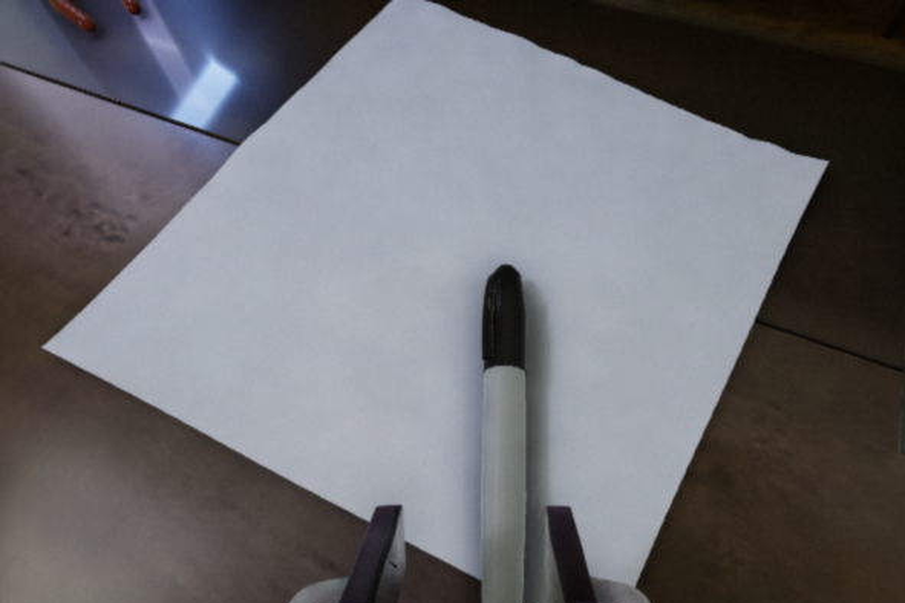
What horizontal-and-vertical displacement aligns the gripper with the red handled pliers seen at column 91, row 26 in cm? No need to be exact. Jog 26cm left and 20cm up.
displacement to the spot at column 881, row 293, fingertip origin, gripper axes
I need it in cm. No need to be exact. Roughly 18cm right, 5cm up and 10cm forward.
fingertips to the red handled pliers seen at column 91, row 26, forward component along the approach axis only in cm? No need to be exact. It's 24cm.
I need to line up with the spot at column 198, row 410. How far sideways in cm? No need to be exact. Roughly 11cm left.
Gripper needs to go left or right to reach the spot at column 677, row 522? It's right for the spot at column 677, row 522.
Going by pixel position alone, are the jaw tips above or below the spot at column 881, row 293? The jaw tips appear below the spot at column 881, row 293 in the image.
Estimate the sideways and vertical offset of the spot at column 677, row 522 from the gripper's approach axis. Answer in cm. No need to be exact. You'd move 7cm right and 2cm down.
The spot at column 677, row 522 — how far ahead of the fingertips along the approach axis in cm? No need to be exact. About 4cm.
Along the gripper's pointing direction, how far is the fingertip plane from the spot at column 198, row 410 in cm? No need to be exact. Around 7cm to go.
